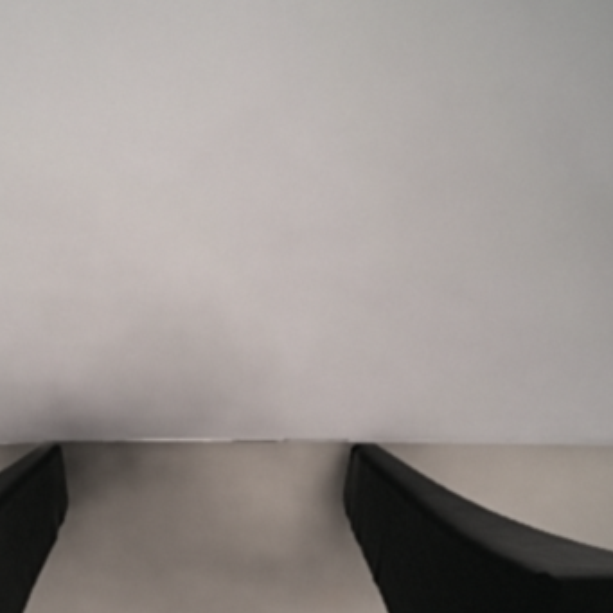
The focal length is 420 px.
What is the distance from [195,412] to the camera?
104 millimetres

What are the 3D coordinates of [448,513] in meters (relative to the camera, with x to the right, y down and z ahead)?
(0.027, 0.043, 0.084)

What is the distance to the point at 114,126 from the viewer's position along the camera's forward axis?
0.290ft

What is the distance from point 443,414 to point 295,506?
0.168 ft

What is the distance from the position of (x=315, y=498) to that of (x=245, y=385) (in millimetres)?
48

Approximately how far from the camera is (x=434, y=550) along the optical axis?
0.262 ft

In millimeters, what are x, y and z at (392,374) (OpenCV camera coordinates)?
(21, 20, 116)

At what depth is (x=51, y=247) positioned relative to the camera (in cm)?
8.8

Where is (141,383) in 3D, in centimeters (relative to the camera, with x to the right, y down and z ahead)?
(-4.3, 2.1, 9.9)

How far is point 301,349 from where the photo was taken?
0.355 feet

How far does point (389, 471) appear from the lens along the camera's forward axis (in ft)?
0.338

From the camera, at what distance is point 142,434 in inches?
4.04

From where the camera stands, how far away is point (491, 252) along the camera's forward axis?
11.5 centimetres

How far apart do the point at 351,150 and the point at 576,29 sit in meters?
0.047

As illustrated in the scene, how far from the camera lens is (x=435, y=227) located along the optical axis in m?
0.110

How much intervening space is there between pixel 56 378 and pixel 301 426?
0.066 metres

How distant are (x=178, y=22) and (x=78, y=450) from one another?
0.334 feet

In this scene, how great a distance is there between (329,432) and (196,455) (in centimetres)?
3.9
